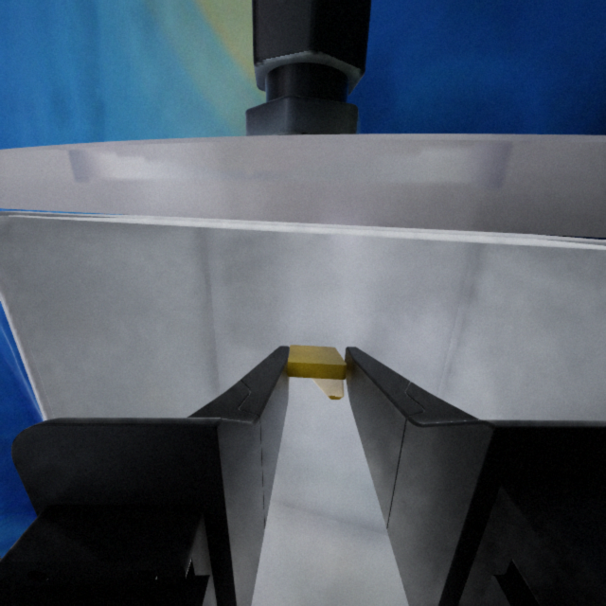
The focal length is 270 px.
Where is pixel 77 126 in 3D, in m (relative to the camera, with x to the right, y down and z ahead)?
(-0.131, -0.102, 0.158)

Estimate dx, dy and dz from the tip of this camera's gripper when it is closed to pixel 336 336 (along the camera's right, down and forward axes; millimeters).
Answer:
(13, -5, 37)

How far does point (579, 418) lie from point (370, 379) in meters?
0.048

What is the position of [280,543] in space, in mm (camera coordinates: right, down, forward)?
(-15, 162, 182)

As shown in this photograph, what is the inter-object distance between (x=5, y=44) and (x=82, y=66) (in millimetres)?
55

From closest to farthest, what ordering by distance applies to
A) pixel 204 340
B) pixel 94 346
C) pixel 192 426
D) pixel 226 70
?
pixel 192 426 → pixel 94 346 → pixel 226 70 → pixel 204 340

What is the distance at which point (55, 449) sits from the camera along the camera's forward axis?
37 millimetres

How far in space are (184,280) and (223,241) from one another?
0.096 feet

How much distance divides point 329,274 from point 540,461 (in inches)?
4.28

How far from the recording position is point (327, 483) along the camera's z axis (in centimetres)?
18.6

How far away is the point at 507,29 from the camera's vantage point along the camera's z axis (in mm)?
102

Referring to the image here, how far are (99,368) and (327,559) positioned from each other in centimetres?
18.3

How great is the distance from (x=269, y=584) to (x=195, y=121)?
0.267 metres

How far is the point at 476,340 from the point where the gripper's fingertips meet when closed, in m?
0.070

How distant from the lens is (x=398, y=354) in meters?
0.144

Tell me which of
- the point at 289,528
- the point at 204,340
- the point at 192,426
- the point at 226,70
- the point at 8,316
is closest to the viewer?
the point at 192,426

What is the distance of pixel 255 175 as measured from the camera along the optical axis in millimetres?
48

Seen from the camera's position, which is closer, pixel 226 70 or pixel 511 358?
pixel 511 358

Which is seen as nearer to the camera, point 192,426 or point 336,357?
point 192,426

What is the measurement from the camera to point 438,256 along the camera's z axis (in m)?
0.124

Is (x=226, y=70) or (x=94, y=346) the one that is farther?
(x=226, y=70)

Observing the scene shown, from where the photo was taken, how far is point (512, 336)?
0.092m

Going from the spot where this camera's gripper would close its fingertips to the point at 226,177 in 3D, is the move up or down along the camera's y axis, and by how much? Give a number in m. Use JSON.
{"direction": "up", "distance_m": 0.046}

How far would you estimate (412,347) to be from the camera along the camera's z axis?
0.461 feet

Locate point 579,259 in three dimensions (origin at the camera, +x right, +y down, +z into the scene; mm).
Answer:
(68, -11, 67)

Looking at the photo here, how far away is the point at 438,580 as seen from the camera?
0.165 feet

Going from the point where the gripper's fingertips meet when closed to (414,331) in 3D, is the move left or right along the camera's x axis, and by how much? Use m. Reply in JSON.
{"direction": "right", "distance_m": 0.051}
